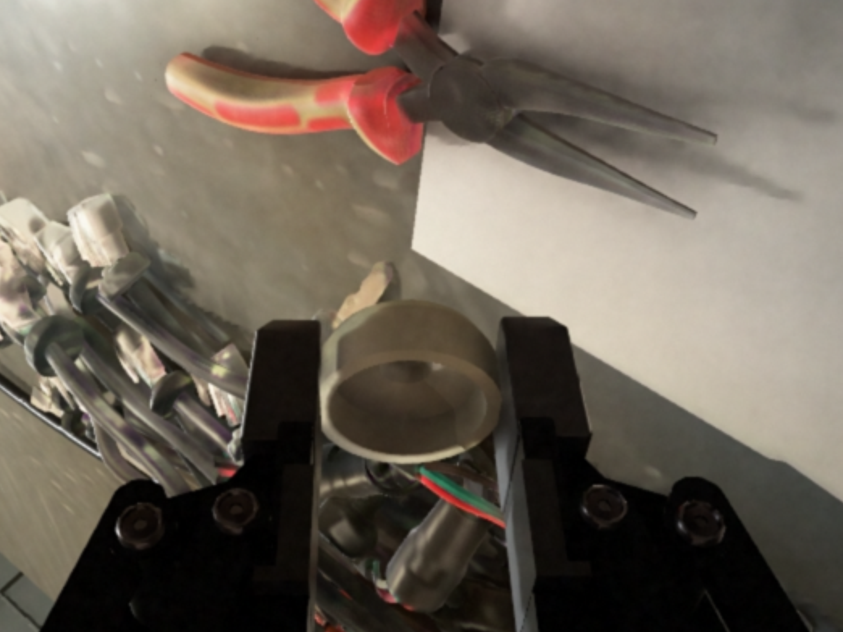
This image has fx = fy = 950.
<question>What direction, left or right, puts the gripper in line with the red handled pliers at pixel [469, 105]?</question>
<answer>Right</answer>
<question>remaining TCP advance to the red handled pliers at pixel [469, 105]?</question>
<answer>Roughly 0.083 metres</answer>
